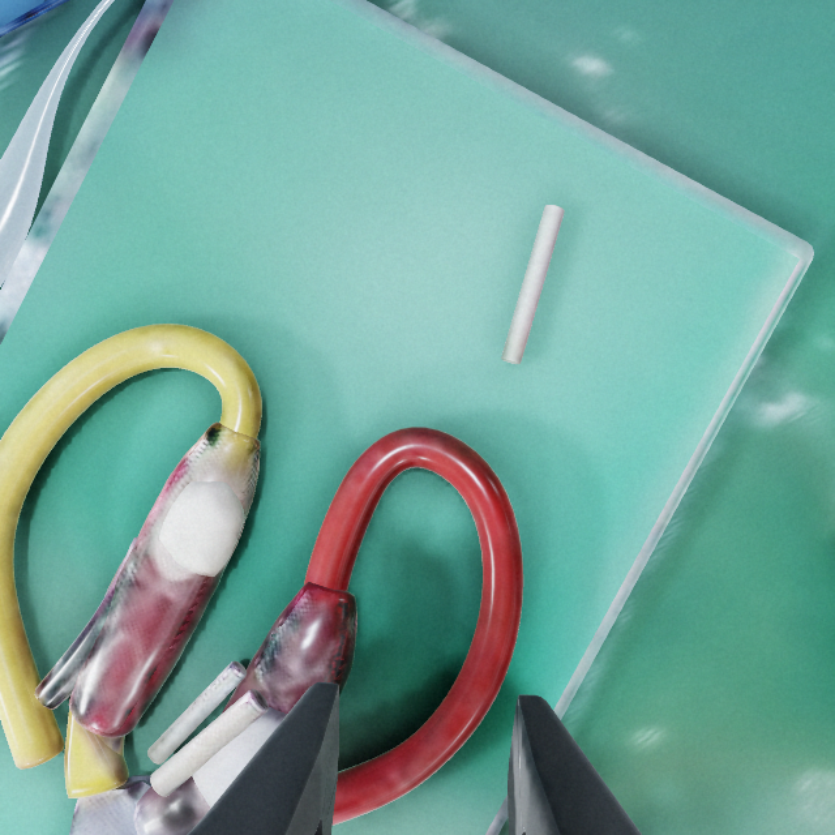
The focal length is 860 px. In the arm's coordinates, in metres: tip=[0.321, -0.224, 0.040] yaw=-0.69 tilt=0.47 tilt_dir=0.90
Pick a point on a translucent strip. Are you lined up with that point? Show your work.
Translucent strip: at (20, 163)
Going straight down, the gripper lands at: (432, 588)
Error right in the picture ≈ -0.103 m
Error up in the picture ≈ 0.095 m
Picture right, in the arm's axes = (cos(yaw), sin(yaw)) = (cos(-0.69), sin(-0.69)) = (0.771, -0.637)
Picture up, in the arm's axes = (-sin(yaw), cos(yaw)) = (0.637, 0.771)
Move = error right × picture right + error up × picture up = -0.103 × (0.771, -0.637) + 0.095 × (0.637, 0.771) = (-0.019, 0.139) m
Target = tip + move = (0.321, -0.224) + (-0.019, 0.139) = (0.302, -0.085) m
Distance to move = √((-0.019)² + 0.139²) = 0.140 m
Lined up (within 0.02 m)? 0.140 ≥ 0.02, so no
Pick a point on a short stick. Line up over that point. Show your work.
Short stick: at (552, 212)
Going straight down, the gripper lands at: (432, 588)
Error right in the picture ≈ 0.023 m
Error up in the picture ≈ 0.089 m
Picture right, in the arm's axes = (cos(yaw), sin(yaw)) = (cos(-0.69), sin(-0.69)) = (0.771, -0.637)
Picture up, in the arm's axes = (-sin(yaw), cos(yaw)) = (0.637, 0.771)
Move = error right × picture right + error up × picture up = 0.023 × (0.771, -0.637) + 0.089 × (0.637, 0.771) = (0.074, 0.054) m
Target = tip + move = (0.321, -0.224) + (0.074, 0.054) = (0.395, -0.170) m
Distance to move = √(0.074² + 0.054²) = 0.092 m
Lined up to begin with (within 0.02 m)? 0.092 ≥ 0.02, so no
